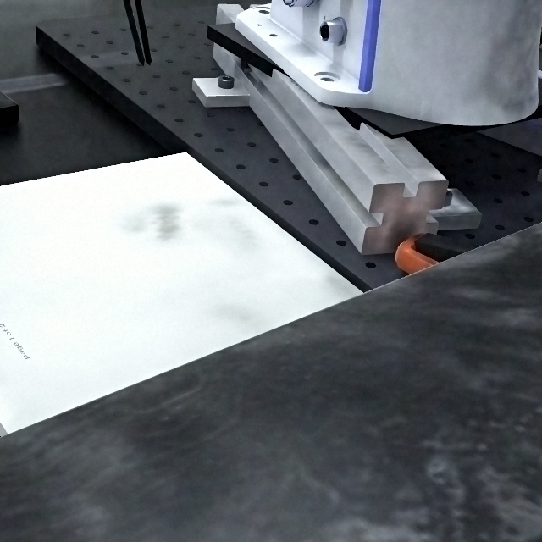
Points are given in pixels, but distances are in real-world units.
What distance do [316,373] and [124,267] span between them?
0.265m

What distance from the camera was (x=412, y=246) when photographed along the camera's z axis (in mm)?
499

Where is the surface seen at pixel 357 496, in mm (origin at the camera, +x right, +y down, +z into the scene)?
(19, 50, 210)

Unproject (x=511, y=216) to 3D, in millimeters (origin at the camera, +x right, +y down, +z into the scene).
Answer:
(146, -33, 581)

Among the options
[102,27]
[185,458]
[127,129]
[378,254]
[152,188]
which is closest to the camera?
[185,458]

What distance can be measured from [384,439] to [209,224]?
32.8 centimetres

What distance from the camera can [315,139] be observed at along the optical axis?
56.8 cm

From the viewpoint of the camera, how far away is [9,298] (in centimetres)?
45.8

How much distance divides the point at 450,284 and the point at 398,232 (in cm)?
23.0

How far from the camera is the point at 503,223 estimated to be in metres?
0.571

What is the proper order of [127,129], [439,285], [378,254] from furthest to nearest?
1. [127,129]
2. [378,254]
3. [439,285]

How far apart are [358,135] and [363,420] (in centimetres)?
33.7

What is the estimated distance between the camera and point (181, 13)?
2.780ft

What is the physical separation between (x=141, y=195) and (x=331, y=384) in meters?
0.341

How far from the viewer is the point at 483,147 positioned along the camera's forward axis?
2.187ft

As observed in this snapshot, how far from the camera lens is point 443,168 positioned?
62.9cm

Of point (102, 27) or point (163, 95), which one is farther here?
point (102, 27)

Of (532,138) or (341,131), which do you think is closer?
(341,131)

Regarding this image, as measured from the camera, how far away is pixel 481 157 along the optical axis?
2.140 feet

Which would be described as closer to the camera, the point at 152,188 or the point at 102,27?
the point at 152,188

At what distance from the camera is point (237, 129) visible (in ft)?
2.112

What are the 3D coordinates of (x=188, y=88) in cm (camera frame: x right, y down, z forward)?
(-6.0, -13.3, 69.7)

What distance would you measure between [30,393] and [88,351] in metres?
0.038
